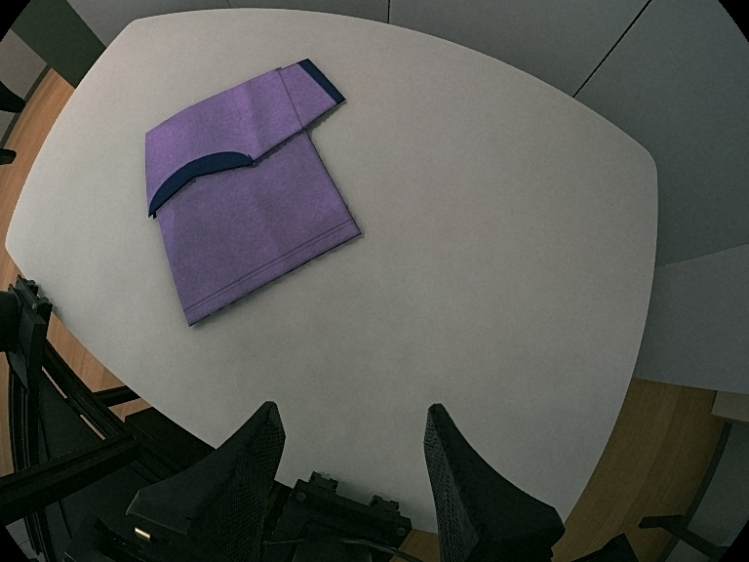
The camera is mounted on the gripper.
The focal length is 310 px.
The axial distance from the jaws to the spot at pixel x=278, y=551 is 1.7 cm.
The axial distance from the jaws to the spot at pixel x=272, y=524 is 8.4 cm.
The axial distance from the jaws to the spot at pixel x=358, y=552 is 1.3 cm.
Taken left-right from the claw, the spot at pixel x=272, y=524 is located 12.2 cm to the left.
Depth aside, aligning with the spot at pixel x=278, y=551 needs a move of 8.4 cm to the left and 22.1 cm down.
The gripper's vertical error to the spot at pixel x=358, y=552, expressed in its own frame, is 18.8 cm down.
